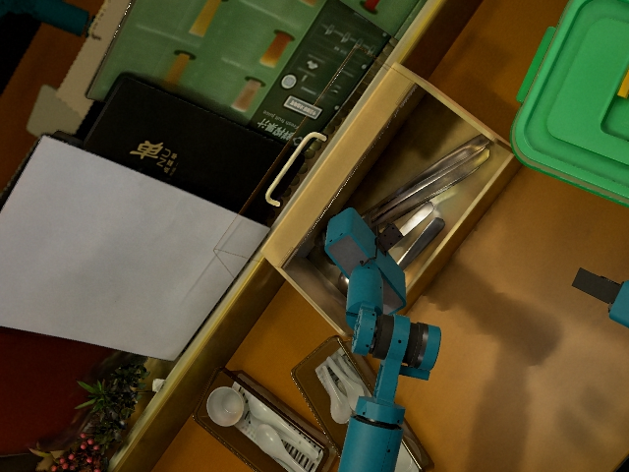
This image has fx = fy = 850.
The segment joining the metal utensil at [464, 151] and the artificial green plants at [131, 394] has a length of 71 cm.
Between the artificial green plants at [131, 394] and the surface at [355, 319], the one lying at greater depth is the artificial green plants at [131, 394].
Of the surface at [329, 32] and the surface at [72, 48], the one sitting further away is the surface at [329, 32].
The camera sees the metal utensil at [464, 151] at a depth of 132 cm.
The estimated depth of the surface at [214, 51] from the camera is 121 cm.
